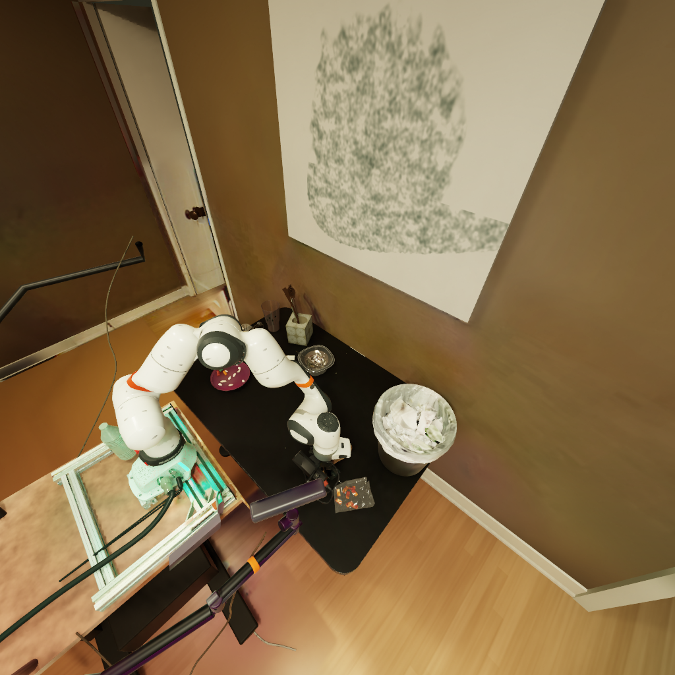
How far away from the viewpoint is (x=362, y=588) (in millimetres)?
1512

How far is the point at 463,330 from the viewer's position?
116.9cm

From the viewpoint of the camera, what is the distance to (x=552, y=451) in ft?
3.873

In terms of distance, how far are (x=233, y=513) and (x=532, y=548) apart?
1.574 m

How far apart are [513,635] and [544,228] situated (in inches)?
69.30

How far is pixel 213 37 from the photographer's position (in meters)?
1.252

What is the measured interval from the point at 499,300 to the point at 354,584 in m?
1.496

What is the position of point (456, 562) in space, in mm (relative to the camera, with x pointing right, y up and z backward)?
(613, -1161, -1598)

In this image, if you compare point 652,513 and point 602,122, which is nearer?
point 602,122

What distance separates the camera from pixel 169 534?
975 millimetres

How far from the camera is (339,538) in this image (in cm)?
105.8

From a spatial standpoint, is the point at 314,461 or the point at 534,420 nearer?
the point at 314,461

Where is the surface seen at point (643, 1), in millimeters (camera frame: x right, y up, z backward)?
(547, 601, -554)

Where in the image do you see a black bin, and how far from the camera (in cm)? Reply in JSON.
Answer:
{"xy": [405, 420], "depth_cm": 111.0}

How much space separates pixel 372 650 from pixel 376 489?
817 millimetres

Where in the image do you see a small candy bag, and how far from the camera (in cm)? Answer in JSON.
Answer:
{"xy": [351, 498], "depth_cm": 112.8}

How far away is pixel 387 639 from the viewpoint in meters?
1.385

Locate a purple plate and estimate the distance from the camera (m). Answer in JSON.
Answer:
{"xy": [244, 374], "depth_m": 1.549}

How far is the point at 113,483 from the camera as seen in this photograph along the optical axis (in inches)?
43.95

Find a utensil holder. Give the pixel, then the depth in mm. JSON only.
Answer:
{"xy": [293, 331], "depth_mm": 1651}

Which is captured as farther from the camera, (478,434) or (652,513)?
(478,434)
